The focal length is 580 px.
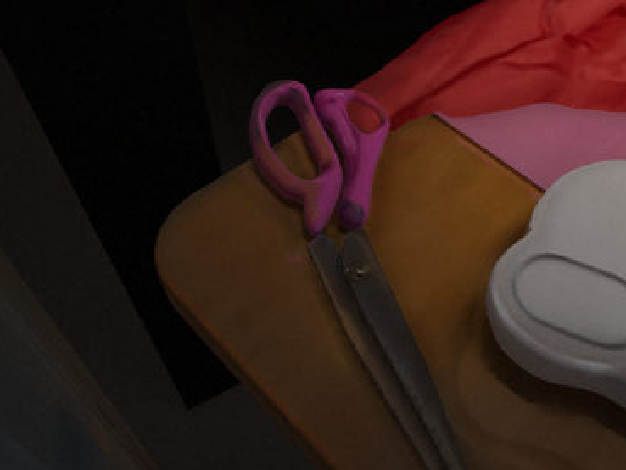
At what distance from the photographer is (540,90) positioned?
322mm

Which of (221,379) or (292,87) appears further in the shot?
(221,379)

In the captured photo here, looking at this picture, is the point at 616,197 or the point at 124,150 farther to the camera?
the point at 124,150

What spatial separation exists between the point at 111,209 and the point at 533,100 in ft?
1.42

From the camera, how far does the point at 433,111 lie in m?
0.33

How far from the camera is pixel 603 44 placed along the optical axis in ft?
1.06

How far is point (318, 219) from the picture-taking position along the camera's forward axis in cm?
26.7

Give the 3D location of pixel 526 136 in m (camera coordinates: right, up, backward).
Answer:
(0.119, 0.055, -0.313)

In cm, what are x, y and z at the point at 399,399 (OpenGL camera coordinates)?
(3.4, -6.4, -22.2)

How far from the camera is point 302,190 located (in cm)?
27.8

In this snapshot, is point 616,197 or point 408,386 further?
point 616,197

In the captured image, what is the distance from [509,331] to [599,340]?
32 millimetres

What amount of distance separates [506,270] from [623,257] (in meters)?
0.05

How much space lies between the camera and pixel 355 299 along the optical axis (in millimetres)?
248

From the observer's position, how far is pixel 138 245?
65.7 cm

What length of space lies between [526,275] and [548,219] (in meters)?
0.03

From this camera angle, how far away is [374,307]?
244 mm

